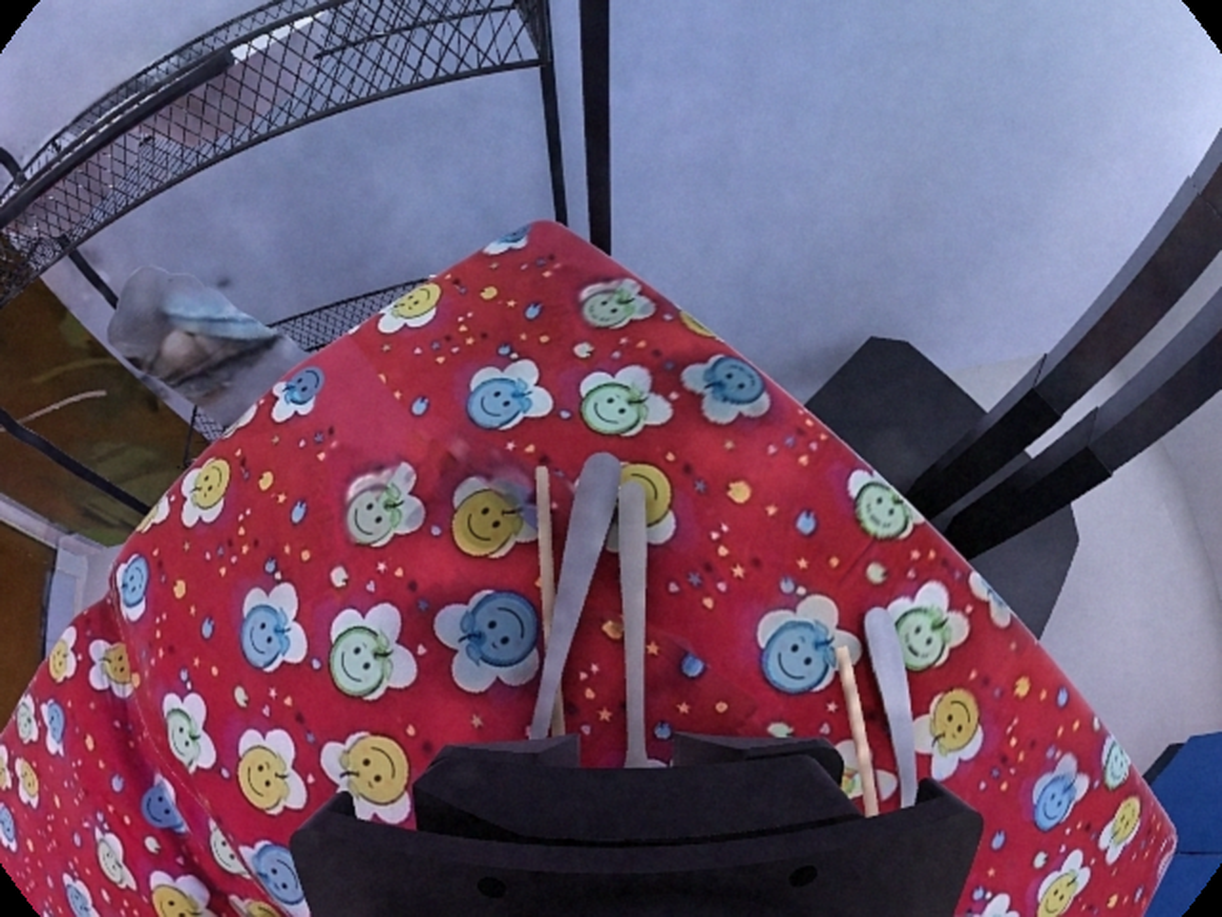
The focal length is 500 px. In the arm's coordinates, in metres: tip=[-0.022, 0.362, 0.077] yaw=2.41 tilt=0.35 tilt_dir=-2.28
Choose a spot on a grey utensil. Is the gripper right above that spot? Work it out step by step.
Grey utensil: at (883, 652)
Spot straight below the gripper: (625, 747)
Error right in the image ≈ 0.097 m
Error up in the image ≈ 0.027 m
Image right, in the arm's axes = (cos(yaw), sin(yaw)) = (cos(2.41), sin(2.41)) = (-0.744, 0.668)
Image up, in the arm's axes = (-sin(yaw), cos(yaw)) = (-0.668, -0.744)
Move = error right × image right + error up × image up = 0.097 × (-0.744, 0.668) + 0.027 × (-0.668, -0.744) = (-0.090, 0.045) m
Goal = tip + move = (-0.022, 0.362) + (-0.090, 0.045) = (-0.112, 0.407) m
Length of the move = √((-0.090)² + 0.045²) = 0.101 m
Lined up (within 0.02 m)? 0.101 ≥ 0.02, so no
